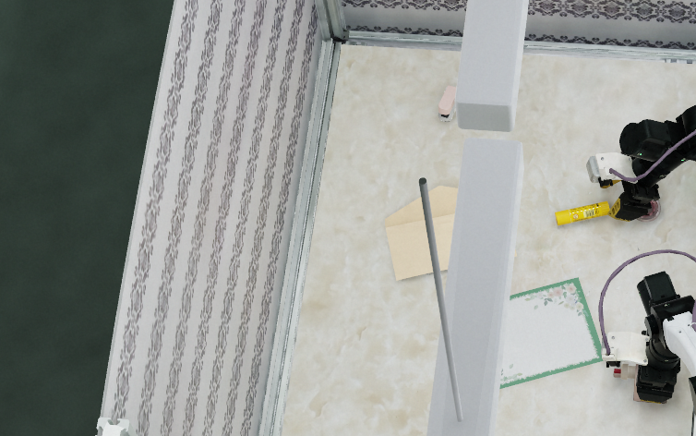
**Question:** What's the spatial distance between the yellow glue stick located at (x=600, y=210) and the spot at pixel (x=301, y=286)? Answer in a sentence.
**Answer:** From the yellow glue stick located at (x=600, y=210) to the spot at pixel (x=301, y=286) it is 1.8 feet.

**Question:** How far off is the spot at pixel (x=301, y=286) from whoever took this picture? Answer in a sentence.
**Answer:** The scene depth at the spot at pixel (x=301, y=286) is 11.8 feet.

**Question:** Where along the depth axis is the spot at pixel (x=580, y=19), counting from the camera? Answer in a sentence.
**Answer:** The range from the camera to the spot at pixel (x=580, y=19) is 12.3 feet.

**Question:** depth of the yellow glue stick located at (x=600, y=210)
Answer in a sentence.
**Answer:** The range from the camera to the yellow glue stick located at (x=600, y=210) is 11.7 feet.

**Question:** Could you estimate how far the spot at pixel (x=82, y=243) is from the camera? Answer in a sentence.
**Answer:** The range from the camera to the spot at pixel (x=82, y=243) is 15.0 feet.

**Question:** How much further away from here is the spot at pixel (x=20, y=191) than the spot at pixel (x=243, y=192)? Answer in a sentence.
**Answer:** The distance from the camera to the spot at pixel (x=20, y=191) exceeds that to the spot at pixel (x=243, y=192) by 4.5 feet.

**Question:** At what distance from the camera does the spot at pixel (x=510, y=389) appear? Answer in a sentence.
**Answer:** The camera is separated from the spot at pixel (x=510, y=389) by 11.3 feet.

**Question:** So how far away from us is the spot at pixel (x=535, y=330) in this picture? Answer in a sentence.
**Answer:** From the lens, the spot at pixel (x=535, y=330) is about 11.5 feet away.

